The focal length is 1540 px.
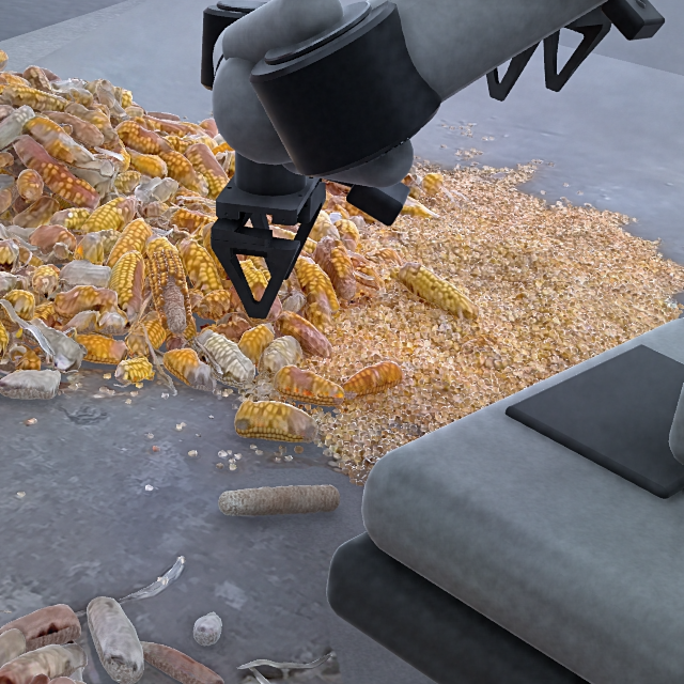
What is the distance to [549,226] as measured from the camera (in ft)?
6.78

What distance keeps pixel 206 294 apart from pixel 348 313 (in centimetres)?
16.5

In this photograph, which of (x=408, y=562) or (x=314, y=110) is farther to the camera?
(x=408, y=562)

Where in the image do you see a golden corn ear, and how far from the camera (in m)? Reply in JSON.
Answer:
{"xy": [199, 255], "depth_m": 1.683}

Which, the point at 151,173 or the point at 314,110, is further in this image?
the point at 151,173

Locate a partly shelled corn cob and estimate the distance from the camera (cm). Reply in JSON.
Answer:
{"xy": [174, 282], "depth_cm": 162.1}

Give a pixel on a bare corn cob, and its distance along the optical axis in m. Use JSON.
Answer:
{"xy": [325, 499], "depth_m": 1.387}

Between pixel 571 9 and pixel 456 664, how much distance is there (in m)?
0.49

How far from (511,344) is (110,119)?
626mm

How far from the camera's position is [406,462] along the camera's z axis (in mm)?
1125

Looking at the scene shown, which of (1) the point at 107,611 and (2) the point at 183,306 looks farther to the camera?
(2) the point at 183,306

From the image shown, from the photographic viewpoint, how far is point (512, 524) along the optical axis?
107.1 centimetres

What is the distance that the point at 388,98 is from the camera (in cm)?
78.9

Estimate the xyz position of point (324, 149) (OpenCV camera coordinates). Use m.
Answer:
(-0.009, -0.100, 0.799)

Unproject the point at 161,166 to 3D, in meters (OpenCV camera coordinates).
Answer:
(-0.224, -0.219, 1.912)

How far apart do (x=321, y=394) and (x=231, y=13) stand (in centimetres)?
57.7

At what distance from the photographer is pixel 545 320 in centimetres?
176.5

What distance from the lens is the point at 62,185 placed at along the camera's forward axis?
1814mm

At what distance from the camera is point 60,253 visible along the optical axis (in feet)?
5.60

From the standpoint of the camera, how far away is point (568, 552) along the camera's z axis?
1047 mm
